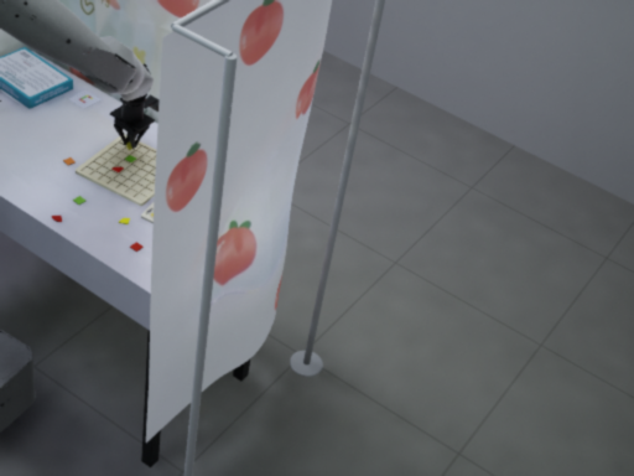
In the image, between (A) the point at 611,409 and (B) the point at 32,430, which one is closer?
(B) the point at 32,430

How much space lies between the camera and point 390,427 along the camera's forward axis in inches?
128.82

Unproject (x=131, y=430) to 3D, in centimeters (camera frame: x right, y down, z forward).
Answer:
(-55.2, 57.4, 312.3)

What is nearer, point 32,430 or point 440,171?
point 32,430

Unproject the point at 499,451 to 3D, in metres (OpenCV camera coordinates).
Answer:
(0.568, 0.664, 3.261)

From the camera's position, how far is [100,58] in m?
2.198

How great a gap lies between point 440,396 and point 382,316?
375 mm

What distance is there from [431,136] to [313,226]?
827 mm

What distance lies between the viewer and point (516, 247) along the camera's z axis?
13.131 feet

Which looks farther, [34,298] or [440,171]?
[440,171]

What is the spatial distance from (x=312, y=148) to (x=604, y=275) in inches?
49.59

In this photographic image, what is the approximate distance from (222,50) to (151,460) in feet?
5.037

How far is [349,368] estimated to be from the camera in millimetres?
3427

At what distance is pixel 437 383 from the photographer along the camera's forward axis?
3433 mm

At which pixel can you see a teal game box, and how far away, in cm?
(32, 89), 300.5 cm

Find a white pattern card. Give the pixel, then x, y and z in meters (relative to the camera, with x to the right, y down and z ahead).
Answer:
(88,97), at (-0.670, -0.412, 3.072)

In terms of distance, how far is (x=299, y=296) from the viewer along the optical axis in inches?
143.25

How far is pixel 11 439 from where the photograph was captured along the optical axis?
304.0 centimetres

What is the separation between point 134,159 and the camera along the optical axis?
287.9 cm
